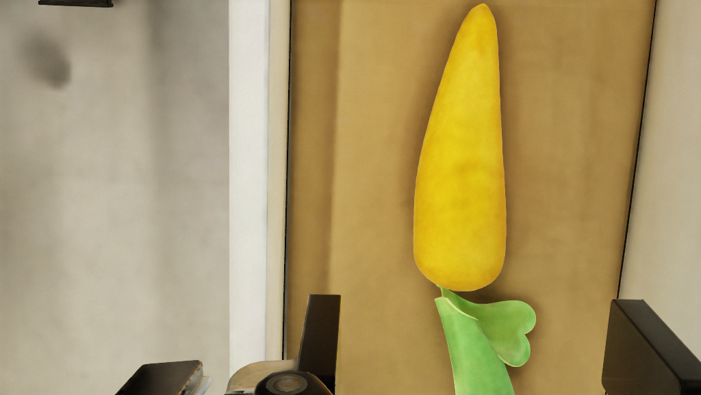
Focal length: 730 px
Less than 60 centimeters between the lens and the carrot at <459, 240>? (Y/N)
Y.
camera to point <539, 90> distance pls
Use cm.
30.1 centimeters.
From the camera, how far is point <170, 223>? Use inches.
32.4 inches.
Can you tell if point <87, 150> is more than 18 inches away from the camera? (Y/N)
Y.
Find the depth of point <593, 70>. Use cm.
30.4 centimeters.
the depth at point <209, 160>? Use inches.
31.6 inches.
